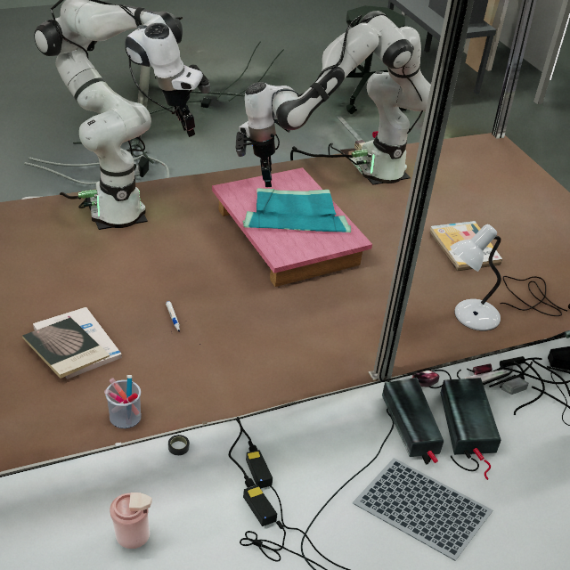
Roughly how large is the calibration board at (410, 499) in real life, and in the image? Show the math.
Physical size ≈ 28.3 cm
Opposite edges: (373, 479), (474, 535)
Size in the image = sqrt((474 - 373)^2 + (535 - 479)^2) = 115 px
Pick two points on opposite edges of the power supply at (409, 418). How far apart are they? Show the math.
Physical size ≈ 10.5 cm
Opposite edges: (395, 425), (430, 410)
Size in the image = sqrt((430 - 395)^2 + (425 - 410)^2) = 38 px
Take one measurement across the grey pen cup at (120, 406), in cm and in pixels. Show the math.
Physical size ≈ 8.4 cm
Opposite edges: (108, 408), (140, 403)
Size in the image = sqrt((140 - 108)^2 + (408 - 403)^2) = 32 px
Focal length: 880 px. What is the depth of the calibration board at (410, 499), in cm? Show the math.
Distance = focal length * physical size / size in the image = 880 * 28.3 / 115 = 216.6 cm
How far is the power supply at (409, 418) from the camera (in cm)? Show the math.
Distance = focal length * physical size / size in the image = 880 * 10.5 / 38 = 243.2 cm
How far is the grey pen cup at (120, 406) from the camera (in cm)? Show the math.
Distance = focal length * physical size / size in the image = 880 * 8.4 / 32 = 231.0 cm
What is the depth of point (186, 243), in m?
2.96
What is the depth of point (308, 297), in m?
2.81
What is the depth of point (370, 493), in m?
2.22
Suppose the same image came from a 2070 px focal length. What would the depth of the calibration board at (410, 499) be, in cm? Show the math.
Distance = focal length * physical size / size in the image = 2070 * 28.3 / 115 = 509.4 cm
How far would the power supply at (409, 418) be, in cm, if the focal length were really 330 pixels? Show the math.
Distance = focal length * physical size / size in the image = 330 * 10.5 / 38 = 91.2 cm
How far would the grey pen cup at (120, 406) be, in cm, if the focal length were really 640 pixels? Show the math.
Distance = focal length * physical size / size in the image = 640 * 8.4 / 32 = 168.0 cm
